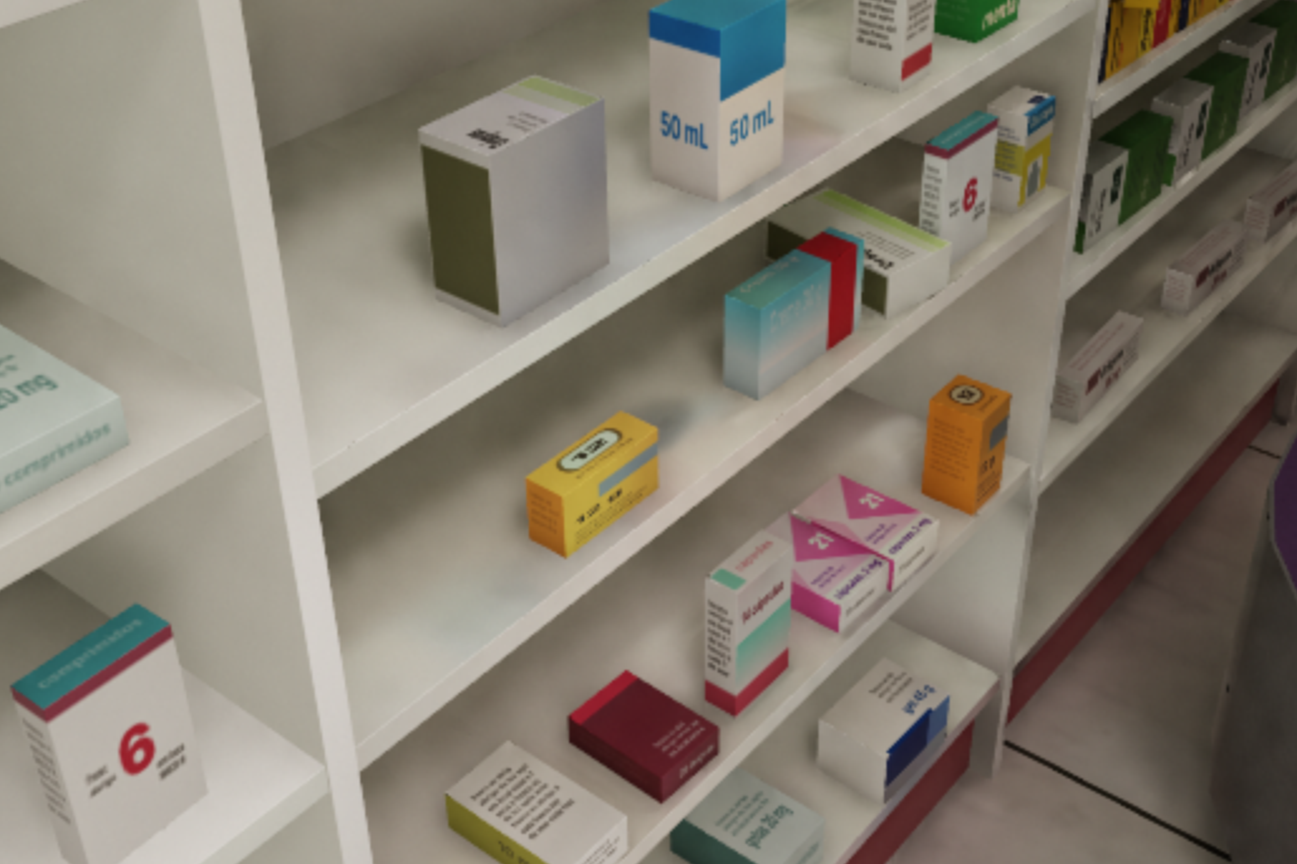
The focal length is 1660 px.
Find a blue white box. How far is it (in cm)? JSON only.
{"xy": [734, 69], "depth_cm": 75.1}
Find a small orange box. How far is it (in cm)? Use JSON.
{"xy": [978, 454], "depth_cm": 113.6}
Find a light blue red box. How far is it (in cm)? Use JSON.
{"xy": [802, 306], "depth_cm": 89.2}
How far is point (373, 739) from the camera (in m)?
0.690
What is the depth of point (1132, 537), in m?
1.487
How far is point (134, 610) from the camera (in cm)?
61.7
